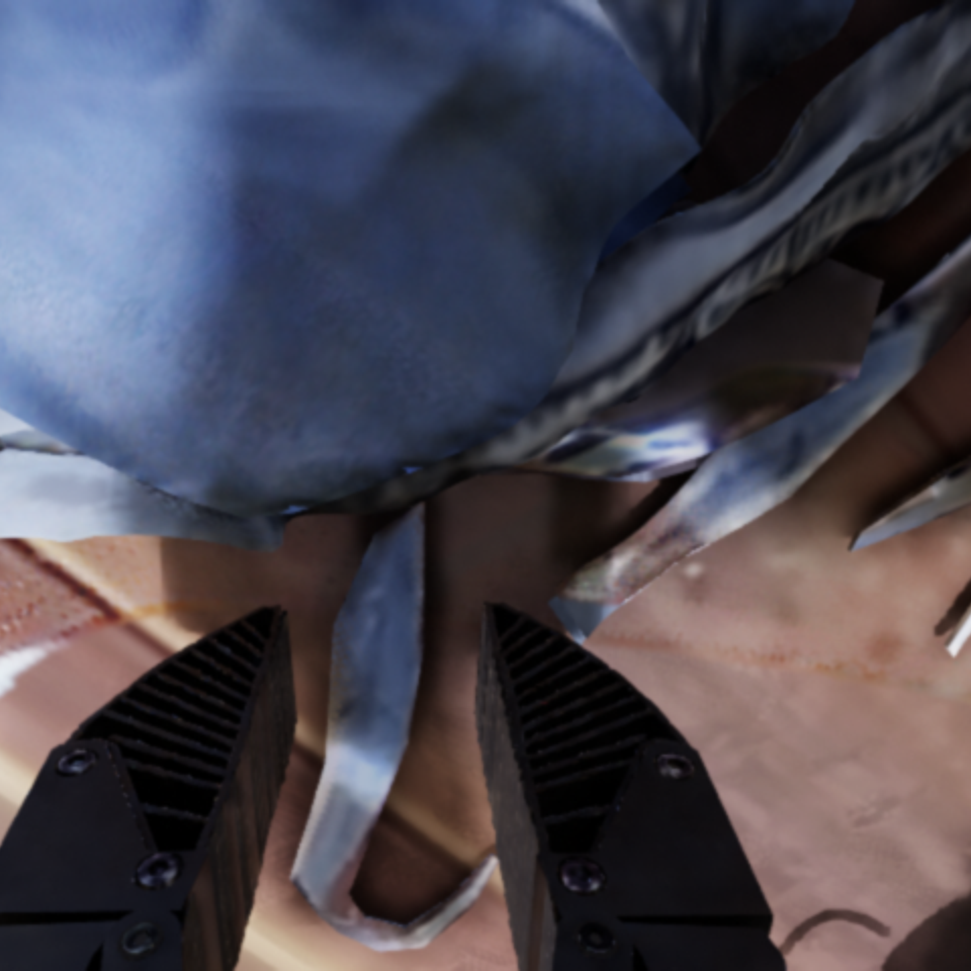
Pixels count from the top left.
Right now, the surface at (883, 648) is 4 inches from the gripper tips.
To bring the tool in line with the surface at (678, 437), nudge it right.
